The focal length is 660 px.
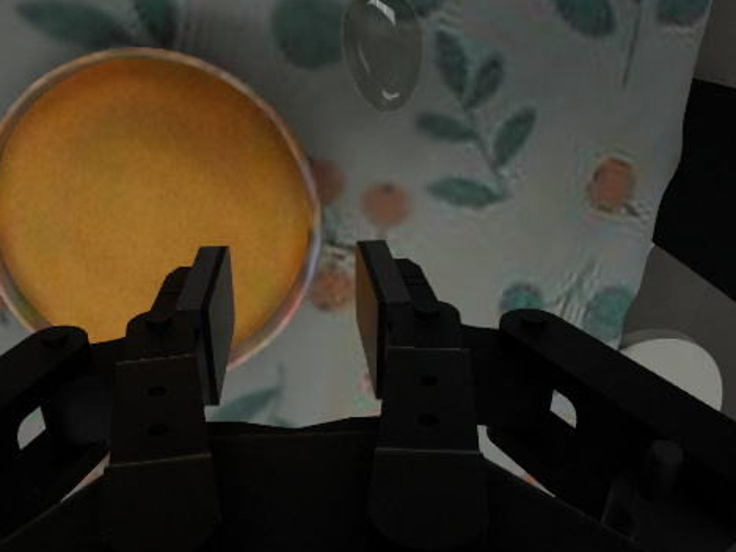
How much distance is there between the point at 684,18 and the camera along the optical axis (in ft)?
0.81

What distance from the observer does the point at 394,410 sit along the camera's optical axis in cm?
8.2

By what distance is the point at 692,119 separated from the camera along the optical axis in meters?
0.48

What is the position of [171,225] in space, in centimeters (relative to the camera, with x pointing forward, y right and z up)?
(20.9, -6.5, 1.7)

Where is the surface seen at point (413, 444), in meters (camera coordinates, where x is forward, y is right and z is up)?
(0.075, 0.005, -0.020)

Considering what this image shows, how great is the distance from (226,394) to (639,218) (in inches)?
8.01

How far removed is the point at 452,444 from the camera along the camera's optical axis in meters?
0.07

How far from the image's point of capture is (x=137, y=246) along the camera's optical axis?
0.21 meters

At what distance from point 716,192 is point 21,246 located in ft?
1.48

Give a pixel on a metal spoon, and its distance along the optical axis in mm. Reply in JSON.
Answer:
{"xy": [378, 50], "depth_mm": 238}

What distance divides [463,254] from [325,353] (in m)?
0.07

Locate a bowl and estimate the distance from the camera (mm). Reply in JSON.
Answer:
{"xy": [35, 325], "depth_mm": 211}

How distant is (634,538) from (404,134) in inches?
7.87

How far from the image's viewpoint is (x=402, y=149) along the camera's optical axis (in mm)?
255

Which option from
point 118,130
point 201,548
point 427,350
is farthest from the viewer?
point 118,130

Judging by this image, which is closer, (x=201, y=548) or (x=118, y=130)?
(x=201, y=548)

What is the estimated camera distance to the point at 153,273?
0.706 ft

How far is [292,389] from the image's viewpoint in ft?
0.96
